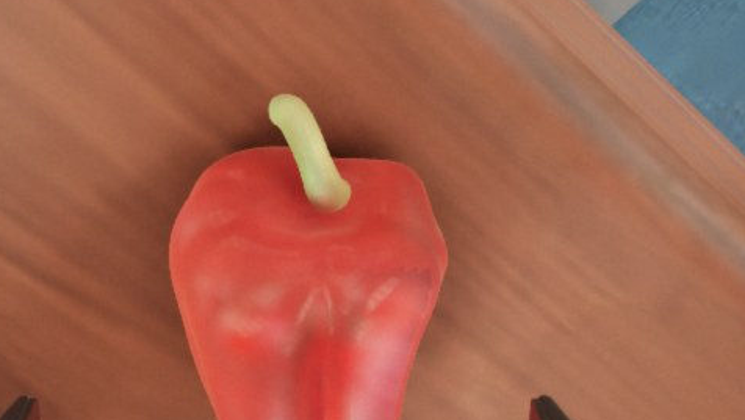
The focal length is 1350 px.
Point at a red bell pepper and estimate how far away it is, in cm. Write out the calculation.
Pixel: (335, 323)
Endpoints: (169, 255), (423, 329)
Apparent size = sqrt((423 - 169)^2 + (329 - 255)^2) = 265 px
Actual size: about 4.8 cm
Distance = focal length * actual size / apparent size = 1350 * 4.8 / 265 = 24.5 cm
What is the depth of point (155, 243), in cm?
27.9
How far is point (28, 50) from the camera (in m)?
0.258
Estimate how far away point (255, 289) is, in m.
0.232
